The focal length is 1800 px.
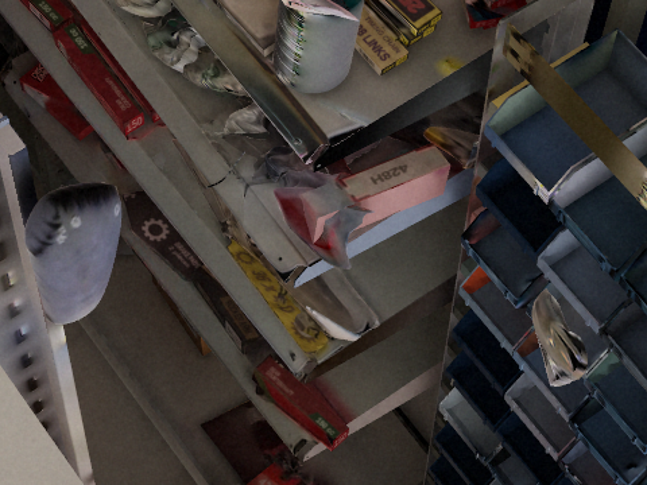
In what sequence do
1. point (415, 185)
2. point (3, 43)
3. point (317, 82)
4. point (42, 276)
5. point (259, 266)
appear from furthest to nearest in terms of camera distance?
point (3, 43) > point (259, 266) > point (415, 185) > point (317, 82) > point (42, 276)

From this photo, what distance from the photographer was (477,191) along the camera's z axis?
205.1cm

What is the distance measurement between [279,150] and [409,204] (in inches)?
6.83

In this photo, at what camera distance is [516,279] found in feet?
7.14

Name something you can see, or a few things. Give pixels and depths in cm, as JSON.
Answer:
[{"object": "chain box", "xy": [392, 23], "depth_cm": 198.7}, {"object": "long red carton", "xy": [117, 97], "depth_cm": 260.0}, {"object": "rounded bluish-grey motorcycle component", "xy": [78, 280], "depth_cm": 152.8}]

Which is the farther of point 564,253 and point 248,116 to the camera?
point 248,116

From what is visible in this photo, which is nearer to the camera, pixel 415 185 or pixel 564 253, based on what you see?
pixel 564 253

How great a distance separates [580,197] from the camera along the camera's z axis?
193.8 centimetres

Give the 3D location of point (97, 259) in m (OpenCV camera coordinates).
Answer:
(-0.190, 0.014, 1.516)

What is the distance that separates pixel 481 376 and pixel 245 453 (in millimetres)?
836

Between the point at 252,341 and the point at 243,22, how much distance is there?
0.86m

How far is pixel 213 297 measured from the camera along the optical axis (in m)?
2.79

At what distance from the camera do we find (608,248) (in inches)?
75.17

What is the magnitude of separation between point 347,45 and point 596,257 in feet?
1.13

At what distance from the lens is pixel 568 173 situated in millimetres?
1875

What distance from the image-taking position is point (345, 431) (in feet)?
8.79

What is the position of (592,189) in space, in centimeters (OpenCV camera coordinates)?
(29.0, -5.7, 194.3)

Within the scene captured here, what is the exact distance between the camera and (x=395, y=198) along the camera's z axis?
219.1 cm
